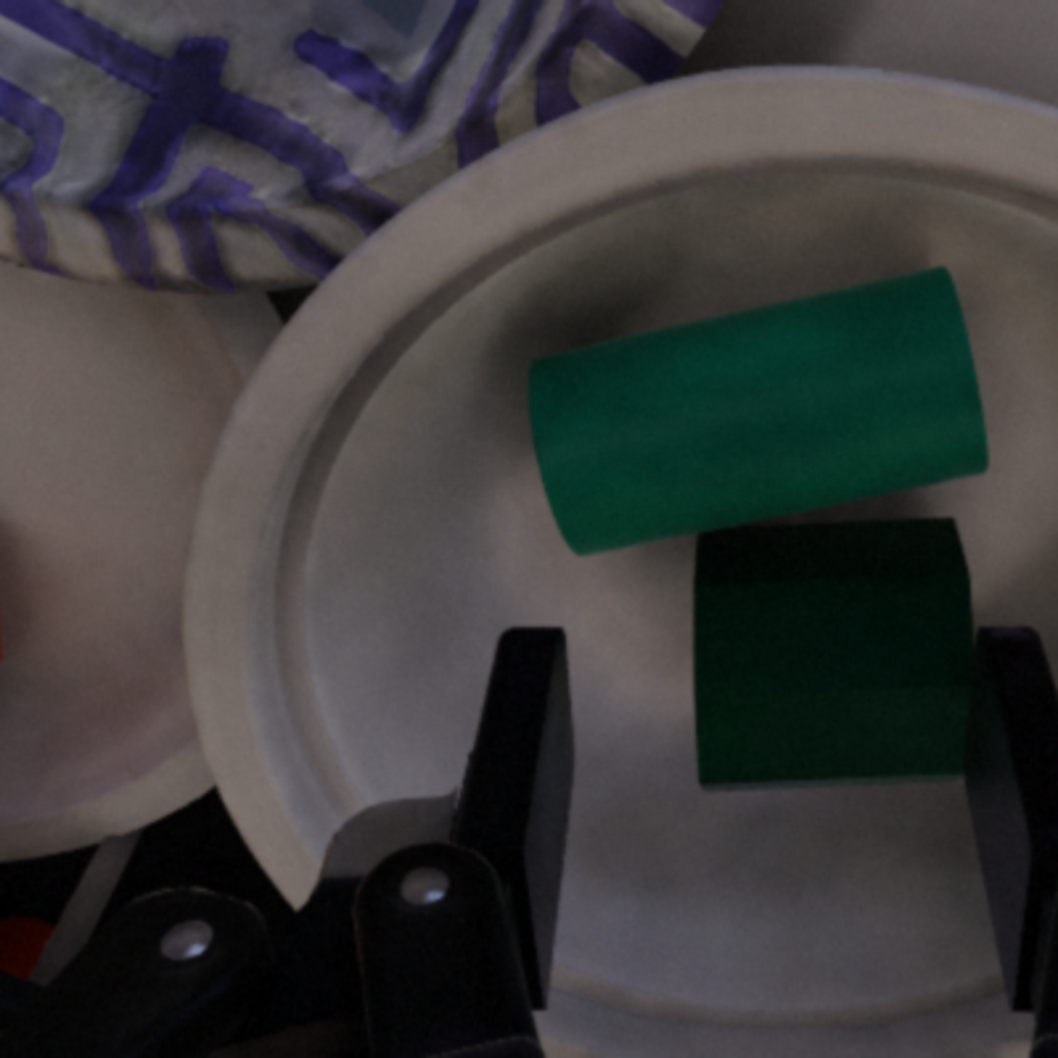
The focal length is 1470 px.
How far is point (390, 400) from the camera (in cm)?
18.5
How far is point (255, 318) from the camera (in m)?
0.20
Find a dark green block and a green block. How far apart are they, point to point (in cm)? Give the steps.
Dark green block: pixel (784, 628), depth ≈ 20.3 cm
Green block: pixel (789, 435), depth ≈ 19.2 cm
Gap across the image ≈ 2.6 cm
Depth gap = 20.3 − 19.2 = 1.1 cm
Straight-line distance = √(gap across the image² + depth gap²) = √(2.6² + 1.1²) = 2.8 cm
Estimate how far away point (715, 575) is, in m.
0.21
